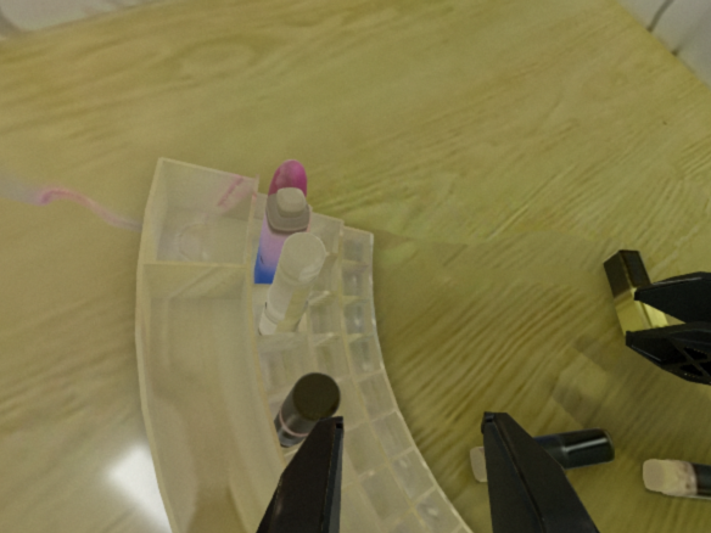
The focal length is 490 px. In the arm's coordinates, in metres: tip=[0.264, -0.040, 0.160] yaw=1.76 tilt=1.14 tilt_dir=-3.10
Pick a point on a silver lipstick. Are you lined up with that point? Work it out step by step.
Silver lipstick: at (287, 301)
Where the gripper would land if it went straight down: (295, 479)
Gap right in the image ≈ -0.017 m
Gap up in the image ≈ 0.069 m
Image right, in the arm's axes = (cos(yaw), sin(yaw)) = (cos(1.76), sin(1.76)) = (-0.188, 0.982)
Image up, in the arm's axes = (-sin(yaw), cos(yaw)) = (-0.982, -0.188)
Move = gap right · image right + gap up · image up = -0.017 · (-0.188, 0.982) + 0.069 · (-0.982, -0.188) = (-0.065, -0.030) m
Goal = tip + move = (0.264, -0.040) + (-0.065, -0.030) = (0.199, -0.070) m
Length of the move = √((-0.065)² + (-0.030)²) = 0.072 m
Lined up (within 0.02 m)? 0.072 ≥ 0.02, so no
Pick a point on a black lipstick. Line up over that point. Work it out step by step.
Black lipstick: at (710, 481)
Where the gripper would land if it went straight down: (295, 479)
Gap right in the image ≈ 0.248 m
Gap up in the image ≈ 0.003 m
Image right, in the arm's axes = (cos(yaw), sin(yaw)) = (cos(1.76), sin(1.76)) = (-0.188, 0.982)
Image up, in the arm's axes = (-sin(yaw), cos(yaw)) = (-0.982, -0.188)
Move = gap right · image right + gap up · image up = 0.248 · (-0.188, 0.982) + 0.003 · (-0.982, -0.188) = (-0.050, 0.243) m
Goal = tip + move = (0.264, -0.040) + (-0.050, 0.243) = (0.214, 0.203) m
Length of the move = √((-0.050)² + 0.243²) = 0.248 m
Already lined up (within 0.02 m)? 0.248 ≥ 0.02, so no
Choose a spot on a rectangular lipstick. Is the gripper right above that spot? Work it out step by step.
Rectangular lipstick: at (631, 264)
Where the gripper would land if it went straight down: (295, 479)
Gap right in the image ≈ 0.228 m
Gap up in the image ≈ 0.150 m
Image right, in the arm's axes = (cos(yaw), sin(yaw)) = (cos(1.76), sin(1.76)) = (-0.188, 0.982)
Image up, in the arm's axes = (-sin(yaw), cos(yaw)) = (-0.982, -0.188)
Move = gap right · image right + gap up · image up = 0.228 · (-0.188, 0.982) + 0.150 · (-0.982, -0.188) = (-0.190, 0.196) m
Goal = tip + move = (0.264, -0.040) + (-0.190, 0.196) = (0.074, 0.156) m
Length of the move = √((-0.190)² + 0.196²) = 0.273 m
Lined up (within 0.02 m)? 0.273 ≥ 0.02, so no
